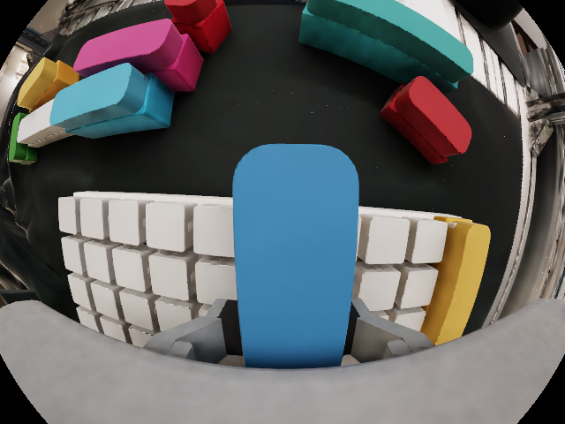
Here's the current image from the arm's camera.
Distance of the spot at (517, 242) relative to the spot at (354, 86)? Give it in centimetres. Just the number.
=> 28.5
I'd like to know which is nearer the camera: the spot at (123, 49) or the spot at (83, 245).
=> spot at (123, 49)
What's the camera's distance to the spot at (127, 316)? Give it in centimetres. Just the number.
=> 11.8
